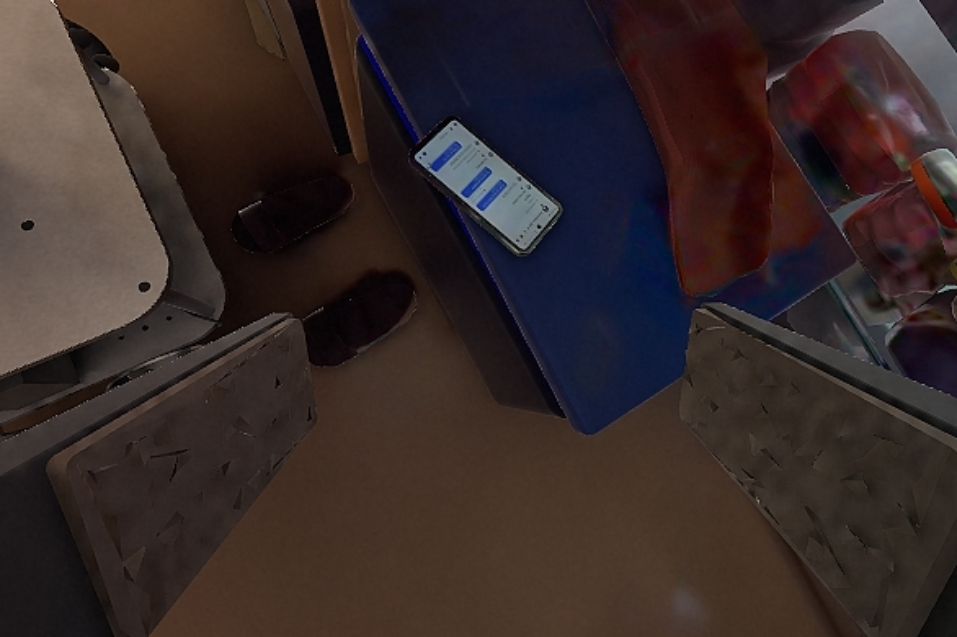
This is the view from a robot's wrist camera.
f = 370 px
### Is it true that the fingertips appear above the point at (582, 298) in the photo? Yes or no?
No.

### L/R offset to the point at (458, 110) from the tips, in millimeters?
I need to move sideways to line up with the point at (458, 110), and the move is 41 millimeters left.

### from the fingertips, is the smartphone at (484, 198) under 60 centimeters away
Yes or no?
Yes.

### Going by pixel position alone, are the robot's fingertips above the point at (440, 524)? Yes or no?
Yes.

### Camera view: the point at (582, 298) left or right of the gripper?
To line up with the point at (582, 298), the gripper must shift right.

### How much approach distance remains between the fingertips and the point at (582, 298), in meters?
Along the gripper's pointing direction, the point at (582, 298) lies ahead of the fingertips by 0.333 meters.

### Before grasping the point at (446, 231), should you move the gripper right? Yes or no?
No.

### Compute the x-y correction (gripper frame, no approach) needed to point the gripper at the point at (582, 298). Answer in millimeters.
The alignment correction needed for the point at (582, 298) in the gripper's frame is 101 millimeters right and 71 millimeters down.

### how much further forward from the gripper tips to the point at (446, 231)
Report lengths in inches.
The forward offset of the point at (446, 231) from the gripper's fingertips along the tool axis is 17.1 inches.

